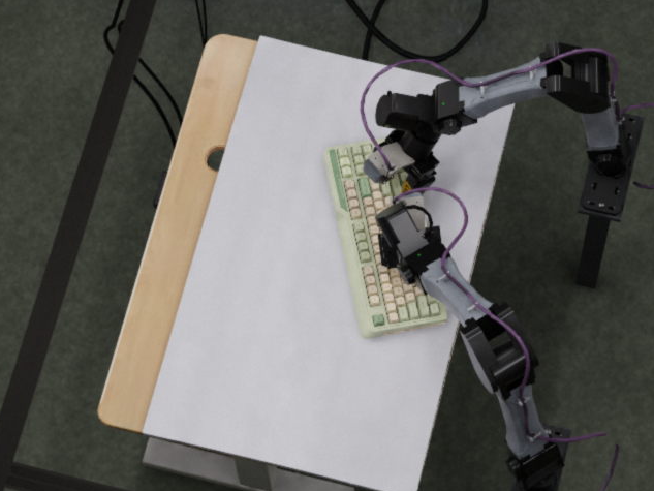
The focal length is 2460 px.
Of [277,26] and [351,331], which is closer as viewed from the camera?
[351,331]

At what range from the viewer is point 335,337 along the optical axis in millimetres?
4446

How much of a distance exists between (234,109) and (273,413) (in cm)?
60.5

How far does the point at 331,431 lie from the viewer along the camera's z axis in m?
4.386

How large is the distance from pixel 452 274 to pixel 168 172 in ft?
2.341

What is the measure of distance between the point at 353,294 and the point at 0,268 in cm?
103.5

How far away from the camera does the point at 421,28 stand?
17.555ft

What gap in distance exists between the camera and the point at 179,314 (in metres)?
4.470

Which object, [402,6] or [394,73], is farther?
[402,6]

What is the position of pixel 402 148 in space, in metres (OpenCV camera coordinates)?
(0.135, -0.173, 4.386)

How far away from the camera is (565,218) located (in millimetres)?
5191

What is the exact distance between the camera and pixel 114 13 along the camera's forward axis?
5385 mm

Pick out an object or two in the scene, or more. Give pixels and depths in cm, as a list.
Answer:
- white board (283, 394): 441.3 cm

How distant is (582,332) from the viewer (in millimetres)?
5104

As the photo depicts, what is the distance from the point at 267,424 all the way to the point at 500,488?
77.6 centimetres

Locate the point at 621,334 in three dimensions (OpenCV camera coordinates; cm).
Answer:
(61.1, 18.4, 510.0)

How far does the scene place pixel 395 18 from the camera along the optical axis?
17.589 ft

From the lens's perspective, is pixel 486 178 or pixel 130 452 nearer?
pixel 486 178
